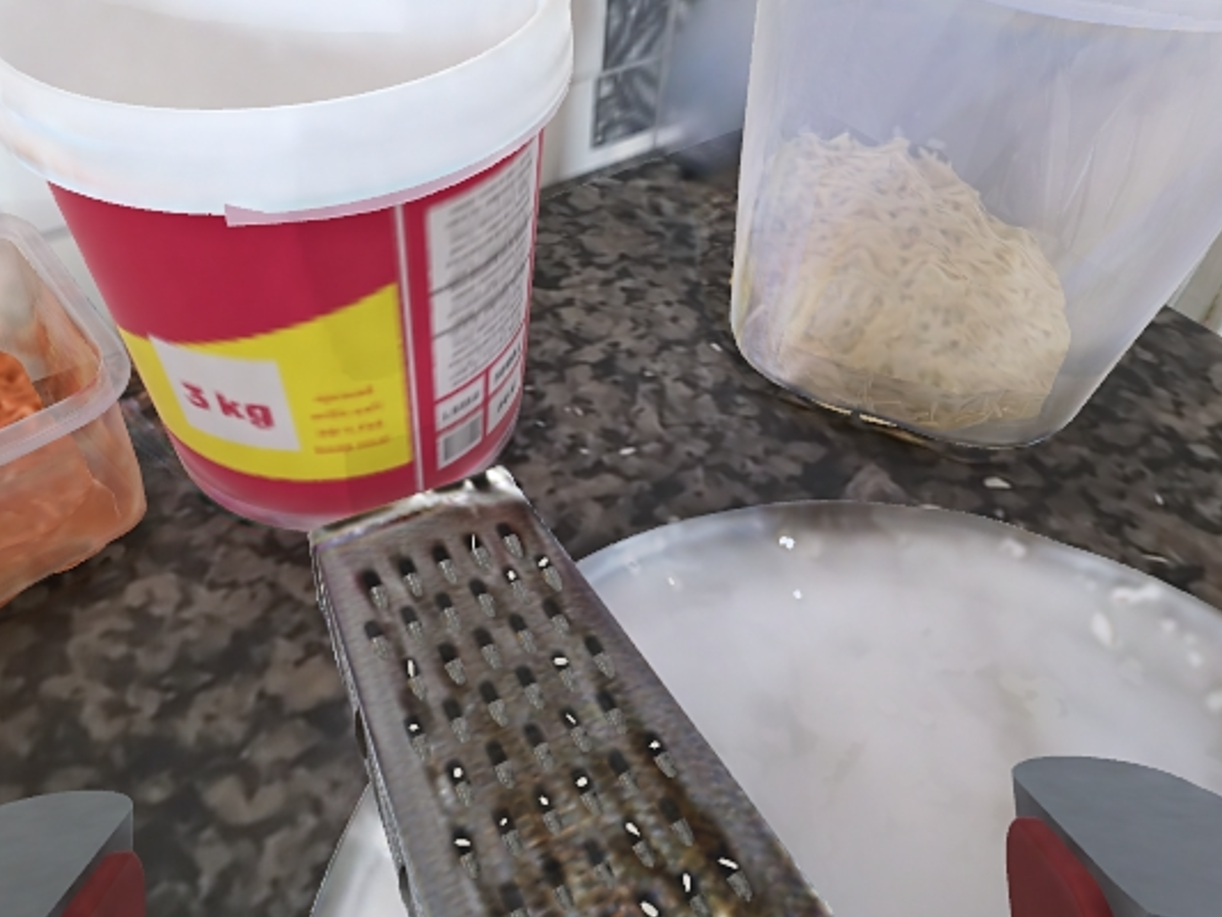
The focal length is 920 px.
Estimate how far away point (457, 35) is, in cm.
36.8
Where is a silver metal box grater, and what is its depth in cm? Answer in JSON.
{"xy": [521, 842], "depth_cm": 21.0}
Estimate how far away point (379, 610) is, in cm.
25.4
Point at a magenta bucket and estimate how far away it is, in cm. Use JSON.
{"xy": [264, 244], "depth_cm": 25.2}
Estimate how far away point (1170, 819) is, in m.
0.098
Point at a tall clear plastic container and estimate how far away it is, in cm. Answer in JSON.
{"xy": [1035, 14], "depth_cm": 25.0}
